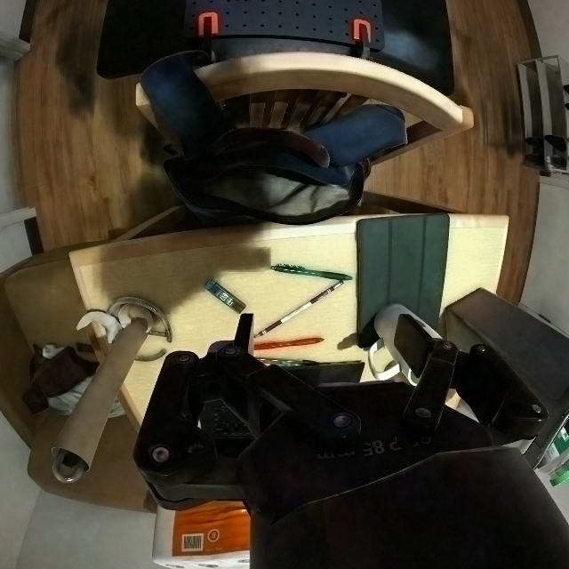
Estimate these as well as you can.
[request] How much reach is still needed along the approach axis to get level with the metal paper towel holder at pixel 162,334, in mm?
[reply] 257 millimetres forward.
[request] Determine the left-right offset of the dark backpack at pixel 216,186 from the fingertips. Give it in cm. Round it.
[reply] Close to 11 centimetres left.
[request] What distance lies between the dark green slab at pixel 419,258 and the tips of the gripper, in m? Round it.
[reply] Around 0.38 metres, I'd say.
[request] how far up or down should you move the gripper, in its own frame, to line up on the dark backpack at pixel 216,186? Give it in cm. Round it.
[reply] The up/down move of the end effector in its own frame that lines it up with the dark backpack at pixel 216,186 is 8 centimetres up.
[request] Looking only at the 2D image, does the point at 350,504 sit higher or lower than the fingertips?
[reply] The point at 350,504 is lower in the 2D image.
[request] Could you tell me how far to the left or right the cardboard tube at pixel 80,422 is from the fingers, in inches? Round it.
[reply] It's 10 inches left.
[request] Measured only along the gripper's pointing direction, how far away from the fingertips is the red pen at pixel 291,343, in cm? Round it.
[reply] Still 29 centimetres.
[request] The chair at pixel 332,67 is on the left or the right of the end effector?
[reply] I'd say right.
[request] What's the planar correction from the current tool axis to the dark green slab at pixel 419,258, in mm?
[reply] Move the gripper 229 millimetres right and 35 millimetres down.
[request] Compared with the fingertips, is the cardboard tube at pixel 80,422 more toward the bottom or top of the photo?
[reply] The cardboard tube at pixel 80,422 is closer to the bottom edge than the fingertips.
